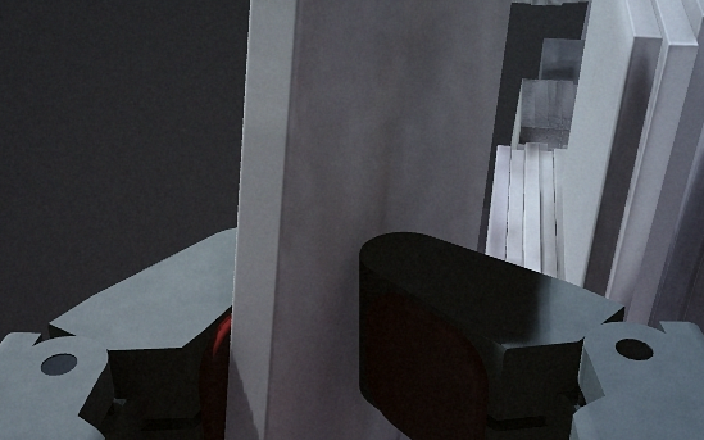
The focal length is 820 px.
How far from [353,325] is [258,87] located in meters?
0.066

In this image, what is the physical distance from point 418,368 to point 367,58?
0.061 meters

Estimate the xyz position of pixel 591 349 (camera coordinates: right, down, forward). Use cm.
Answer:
(4.0, 2.1, 13.8)

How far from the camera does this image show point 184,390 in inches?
5.69

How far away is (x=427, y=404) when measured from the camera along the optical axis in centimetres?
15.8

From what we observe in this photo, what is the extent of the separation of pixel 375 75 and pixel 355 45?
13mm

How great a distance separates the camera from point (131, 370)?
0.142 m

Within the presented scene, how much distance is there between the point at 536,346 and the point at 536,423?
0.060ft

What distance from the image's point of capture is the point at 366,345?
0.169 metres

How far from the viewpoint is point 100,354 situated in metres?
0.136

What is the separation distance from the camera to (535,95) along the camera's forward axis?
6.052 ft

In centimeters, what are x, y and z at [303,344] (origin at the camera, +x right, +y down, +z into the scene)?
(-0.9, 2.4, 15.6)

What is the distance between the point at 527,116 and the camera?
1764mm

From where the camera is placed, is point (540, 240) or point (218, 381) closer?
point (218, 381)

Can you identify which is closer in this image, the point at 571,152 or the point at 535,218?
the point at 571,152

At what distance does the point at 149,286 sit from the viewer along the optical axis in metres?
0.158

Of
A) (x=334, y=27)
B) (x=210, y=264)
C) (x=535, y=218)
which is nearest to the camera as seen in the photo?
(x=334, y=27)
